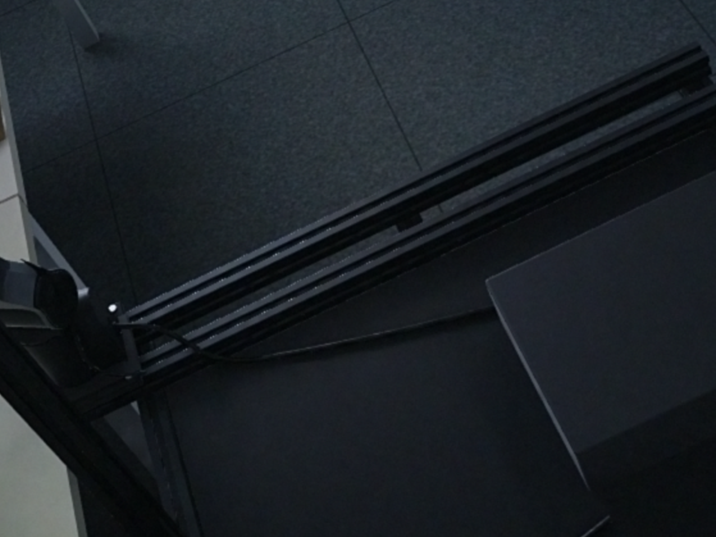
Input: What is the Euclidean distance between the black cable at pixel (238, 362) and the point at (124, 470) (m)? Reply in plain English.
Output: They're about 0.28 metres apart.
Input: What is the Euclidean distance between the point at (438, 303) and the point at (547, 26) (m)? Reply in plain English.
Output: They're about 1.45 metres apart.
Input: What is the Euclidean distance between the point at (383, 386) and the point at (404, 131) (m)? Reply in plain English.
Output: They're about 1.37 metres apart.
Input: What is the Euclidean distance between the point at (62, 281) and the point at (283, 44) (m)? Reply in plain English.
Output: They're about 1.68 metres apart.
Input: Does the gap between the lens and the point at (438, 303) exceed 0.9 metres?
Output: Yes
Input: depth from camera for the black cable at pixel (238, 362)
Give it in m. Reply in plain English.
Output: 1.53 metres, roughly.
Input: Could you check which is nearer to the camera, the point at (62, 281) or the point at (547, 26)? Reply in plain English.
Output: The point at (62, 281) is closer.
